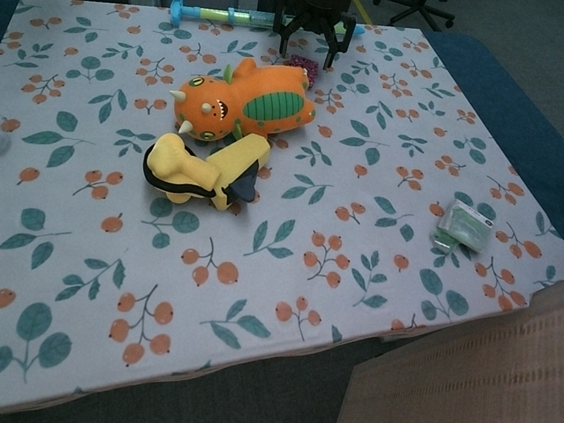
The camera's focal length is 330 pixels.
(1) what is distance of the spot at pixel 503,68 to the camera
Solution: The depth is 84.7 cm.
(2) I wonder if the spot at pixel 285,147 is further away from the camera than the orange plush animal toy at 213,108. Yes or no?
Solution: Yes.
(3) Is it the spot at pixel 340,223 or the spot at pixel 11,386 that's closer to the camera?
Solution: The spot at pixel 11,386 sits closer.
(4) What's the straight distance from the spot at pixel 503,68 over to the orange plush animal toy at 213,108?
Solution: They're about 79.1 cm apart.
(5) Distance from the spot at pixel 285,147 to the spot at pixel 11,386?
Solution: That's roughly 44.9 cm.
